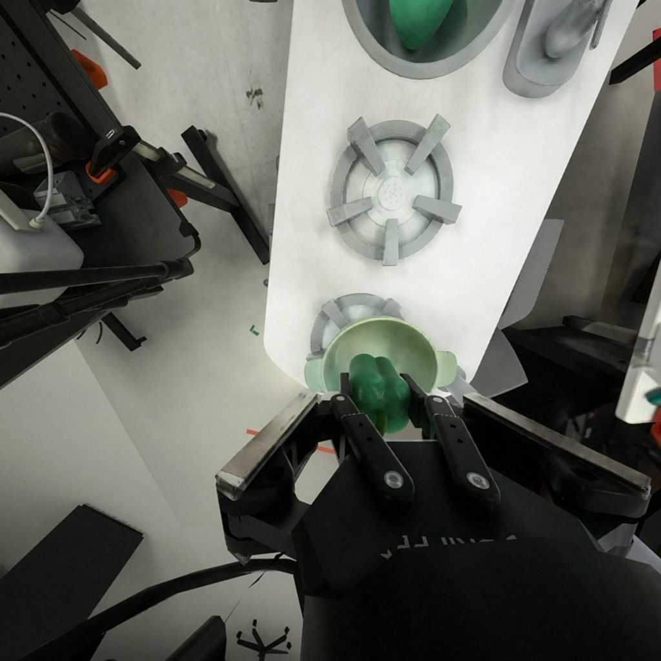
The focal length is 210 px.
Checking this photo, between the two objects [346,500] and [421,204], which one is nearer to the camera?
[346,500]

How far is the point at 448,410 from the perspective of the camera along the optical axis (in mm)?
108

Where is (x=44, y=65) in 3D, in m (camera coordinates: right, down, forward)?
(-0.420, -0.389, 0.314)

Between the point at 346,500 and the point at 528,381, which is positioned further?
the point at 528,381

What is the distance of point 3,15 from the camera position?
294 mm

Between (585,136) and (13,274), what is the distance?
1.681 metres

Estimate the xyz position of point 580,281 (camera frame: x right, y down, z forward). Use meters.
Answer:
(1.269, -0.250, 1.085)

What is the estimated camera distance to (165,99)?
917 millimetres

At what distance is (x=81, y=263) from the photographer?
13.70 inches

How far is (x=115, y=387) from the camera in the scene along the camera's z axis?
4.658ft

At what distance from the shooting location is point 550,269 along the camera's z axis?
1.073 meters

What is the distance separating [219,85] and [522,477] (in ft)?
4.786

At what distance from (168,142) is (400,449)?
1470 millimetres

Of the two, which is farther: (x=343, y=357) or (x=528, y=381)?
(x=528, y=381)

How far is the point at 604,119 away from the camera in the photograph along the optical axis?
0.879m

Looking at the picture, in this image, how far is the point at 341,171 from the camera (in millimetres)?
221

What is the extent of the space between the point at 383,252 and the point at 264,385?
1.304 metres
